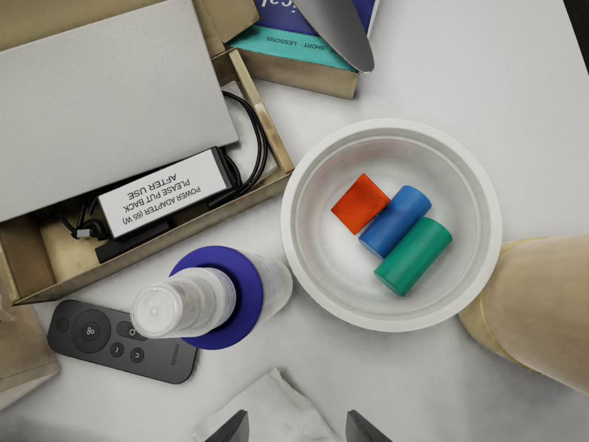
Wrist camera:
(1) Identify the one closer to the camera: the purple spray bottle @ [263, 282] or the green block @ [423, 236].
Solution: The purple spray bottle.
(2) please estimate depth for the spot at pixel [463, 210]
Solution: Approximately 25.0 cm.
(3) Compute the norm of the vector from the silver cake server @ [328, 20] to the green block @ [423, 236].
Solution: Approximately 19.4 cm.
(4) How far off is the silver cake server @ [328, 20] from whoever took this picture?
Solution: Approximately 27.2 cm.
